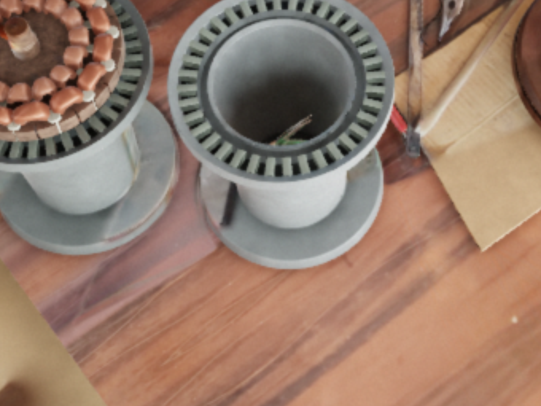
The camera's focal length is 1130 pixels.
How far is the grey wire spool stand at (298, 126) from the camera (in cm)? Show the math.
Real span ≈ 14.3 cm
Endpoints: (175, 126), (386, 126)
Span in pixels = 386 − 175 = 211 px
Distance = focal length × real span / span in pixels = 1130 × 14.3 / 211 = 76.6 cm
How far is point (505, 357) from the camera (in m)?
0.870
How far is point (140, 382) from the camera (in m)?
0.851
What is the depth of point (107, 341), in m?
0.865
